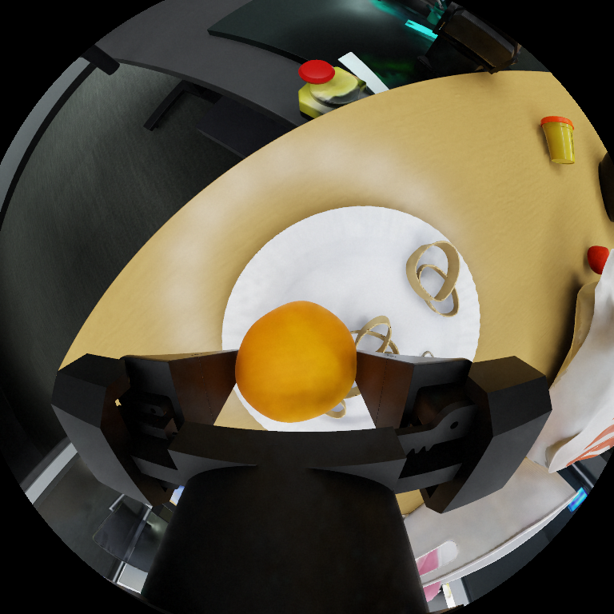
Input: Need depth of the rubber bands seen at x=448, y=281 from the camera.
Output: around 6.0 inches
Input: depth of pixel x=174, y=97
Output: around 28.3 inches
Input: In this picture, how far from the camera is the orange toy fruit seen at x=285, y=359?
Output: around 4.1 inches
